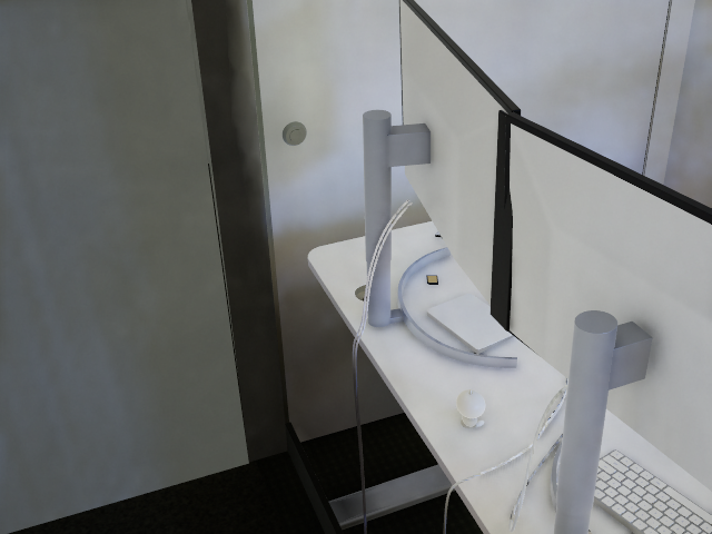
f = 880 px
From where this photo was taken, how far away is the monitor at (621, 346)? 99 centimeters
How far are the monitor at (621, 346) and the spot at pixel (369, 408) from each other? 163 centimeters
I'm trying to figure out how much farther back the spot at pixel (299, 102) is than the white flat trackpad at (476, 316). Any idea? 28 centimeters
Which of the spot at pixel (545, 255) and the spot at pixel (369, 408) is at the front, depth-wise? the spot at pixel (545, 255)
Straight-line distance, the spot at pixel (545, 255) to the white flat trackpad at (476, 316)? 57 centimeters
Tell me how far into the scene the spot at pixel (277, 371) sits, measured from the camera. 236 centimeters
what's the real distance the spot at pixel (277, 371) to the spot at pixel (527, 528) 118 centimeters
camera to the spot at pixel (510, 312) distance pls 133 centimeters
